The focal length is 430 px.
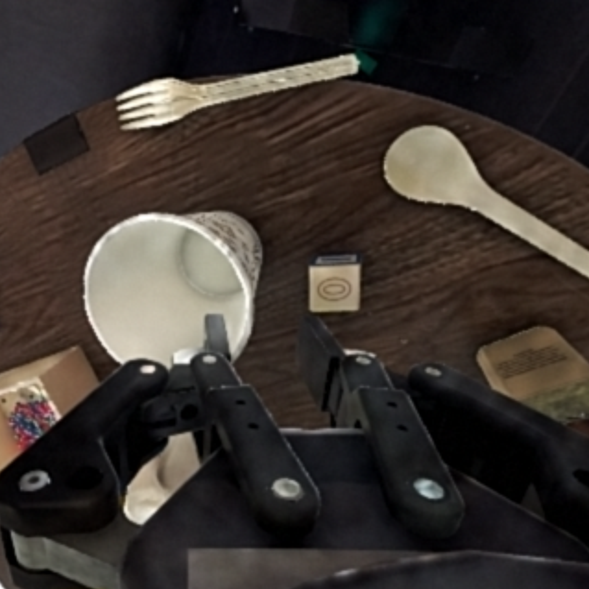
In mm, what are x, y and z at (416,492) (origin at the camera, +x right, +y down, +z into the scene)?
(19, 36, 79)

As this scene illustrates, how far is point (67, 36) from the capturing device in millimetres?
877

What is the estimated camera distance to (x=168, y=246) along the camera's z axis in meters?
0.282

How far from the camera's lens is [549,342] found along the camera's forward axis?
11.14 inches

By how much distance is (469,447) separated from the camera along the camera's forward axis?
0.133 metres

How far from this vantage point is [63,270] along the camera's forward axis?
0.319 m

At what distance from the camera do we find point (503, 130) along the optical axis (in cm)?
27.8

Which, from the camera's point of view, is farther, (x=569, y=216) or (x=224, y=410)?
(x=569, y=216)

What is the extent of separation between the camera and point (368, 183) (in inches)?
11.38

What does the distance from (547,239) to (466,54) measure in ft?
3.136

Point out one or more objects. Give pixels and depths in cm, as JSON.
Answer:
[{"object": "cream cube", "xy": [338, 283], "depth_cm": 27.7}, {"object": "jar", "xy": [540, 370], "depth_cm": 26.4}, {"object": "spoon", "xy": [449, 180], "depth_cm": 28.2}, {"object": "fork", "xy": [172, 95], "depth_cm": 26.7}]

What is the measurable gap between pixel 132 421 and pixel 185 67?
51.77 inches

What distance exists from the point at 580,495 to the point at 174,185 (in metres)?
0.271

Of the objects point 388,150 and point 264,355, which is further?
point 264,355

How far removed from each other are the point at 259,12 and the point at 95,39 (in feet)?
1.324

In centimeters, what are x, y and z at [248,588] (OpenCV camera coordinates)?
(-0.8, 4.3, 5.8)

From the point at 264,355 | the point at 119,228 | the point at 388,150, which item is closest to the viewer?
the point at 119,228

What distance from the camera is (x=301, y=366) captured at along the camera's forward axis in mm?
170
